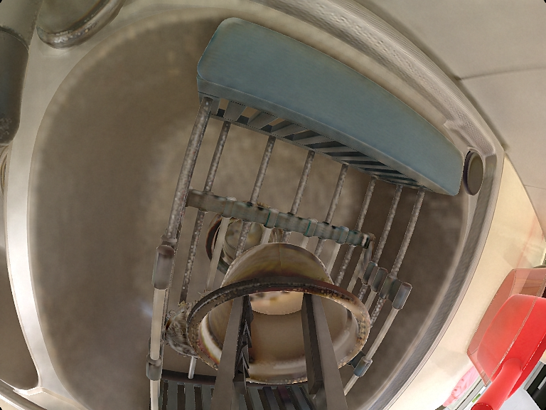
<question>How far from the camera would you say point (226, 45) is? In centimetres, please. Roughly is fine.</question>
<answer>Approx. 8cm.</answer>
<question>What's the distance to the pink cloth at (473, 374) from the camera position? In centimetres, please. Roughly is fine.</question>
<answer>Approx. 30cm.</answer>
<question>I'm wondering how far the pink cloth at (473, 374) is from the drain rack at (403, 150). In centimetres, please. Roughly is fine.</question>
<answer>Approx. 62cm.</answer>
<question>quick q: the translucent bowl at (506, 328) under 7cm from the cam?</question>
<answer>No.</answer>
